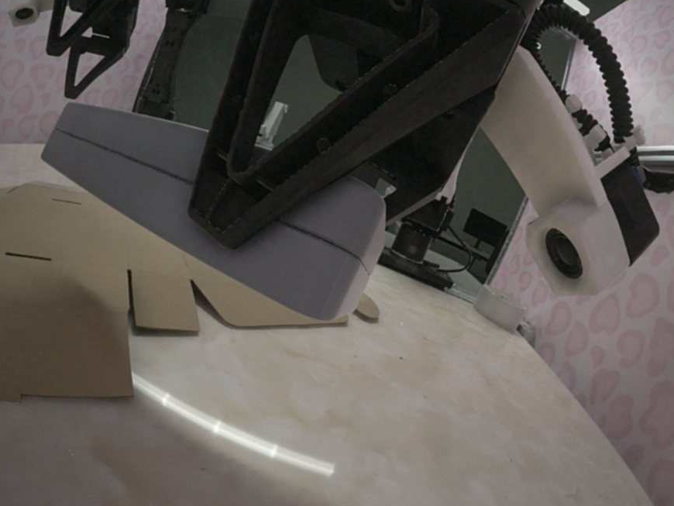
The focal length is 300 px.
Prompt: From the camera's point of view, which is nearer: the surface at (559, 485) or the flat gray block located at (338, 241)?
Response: flat gray block located at (338, 241)

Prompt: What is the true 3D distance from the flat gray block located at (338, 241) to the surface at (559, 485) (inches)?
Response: 9.1

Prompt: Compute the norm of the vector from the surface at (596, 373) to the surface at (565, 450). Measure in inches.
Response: 10.5

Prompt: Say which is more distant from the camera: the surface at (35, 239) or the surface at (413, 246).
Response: surface at (413, 246)

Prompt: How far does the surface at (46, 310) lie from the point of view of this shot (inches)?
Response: 3.8

